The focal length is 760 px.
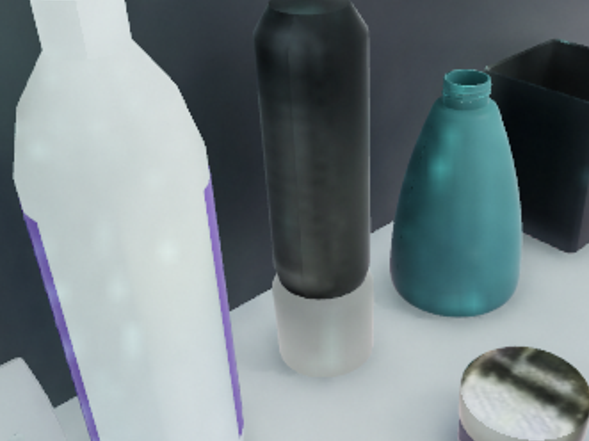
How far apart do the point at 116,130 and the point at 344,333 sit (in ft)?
0.607

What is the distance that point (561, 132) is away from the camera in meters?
0.467

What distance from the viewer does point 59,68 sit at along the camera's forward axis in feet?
0.875

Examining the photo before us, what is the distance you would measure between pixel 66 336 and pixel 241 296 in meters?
0.147

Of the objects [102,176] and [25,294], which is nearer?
[102,176]

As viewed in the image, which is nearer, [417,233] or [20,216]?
[20,216]

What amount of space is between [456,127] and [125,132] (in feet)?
0.668

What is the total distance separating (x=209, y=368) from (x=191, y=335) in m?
0.024

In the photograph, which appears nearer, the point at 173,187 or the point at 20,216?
the point at 173,187

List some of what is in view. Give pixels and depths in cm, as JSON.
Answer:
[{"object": "dark bottle", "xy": [333, 328], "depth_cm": 39.9}, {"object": "white pump bottle", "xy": [143, 278], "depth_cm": 29.1}, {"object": "small jar", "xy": [525, 402], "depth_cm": 34.2}, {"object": "teal bottle", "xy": [443, 239], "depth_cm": 42.8}]

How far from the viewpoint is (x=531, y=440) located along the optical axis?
0.326m

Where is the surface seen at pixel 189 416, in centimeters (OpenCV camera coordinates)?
(-4.5, 8.5, 33.4)

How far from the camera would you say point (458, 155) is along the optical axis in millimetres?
412

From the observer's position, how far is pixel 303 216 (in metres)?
0.366

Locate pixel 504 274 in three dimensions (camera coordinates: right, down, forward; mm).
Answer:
(124, 32, 442)

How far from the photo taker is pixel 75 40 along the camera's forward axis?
10.31 inches

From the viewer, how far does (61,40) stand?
263 millimetres

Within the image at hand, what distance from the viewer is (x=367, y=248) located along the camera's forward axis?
0.393 meters
